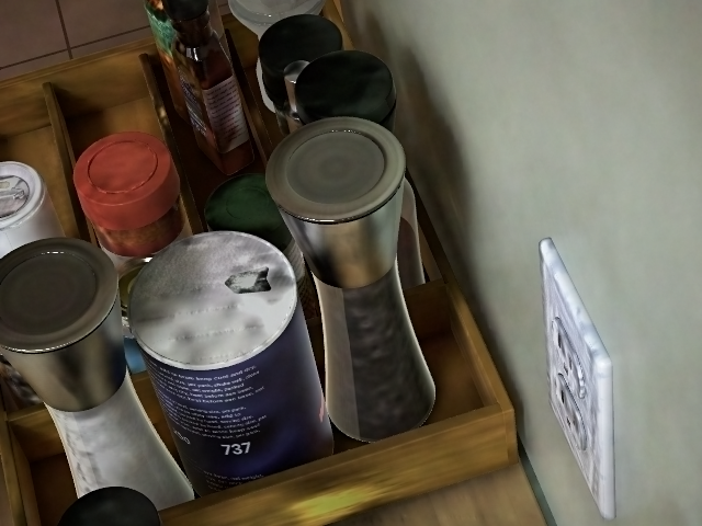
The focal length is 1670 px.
- What is the direct line distance between the pepper grinder at (310, 178) and the sauce bottle at (193, 31)? Reply in plain English.
- ~221 mm
- How much distance separates the camera from the pepper grinder at (310, 178)? Reply in plain English.
- 781 mm.
- Who's closer to the camera, the sauce bottle at (193, 31) or the point at (3, 345)? Reply in plain English.
- It's the point at (3, 345).
- the depth at the point at (511, 44)? Reply in plain English.
- Roughly 632 mm from the viewpoint.
- What's the camera depth reading for the point at (124, 226)? Reply in plain English.
- Roughly 905 mm from the viewpoint.
- Which one's further back, the point at (326, 31) or the point at (499, 104)? Reply in plain English.
- Probably the point at (326, 31).
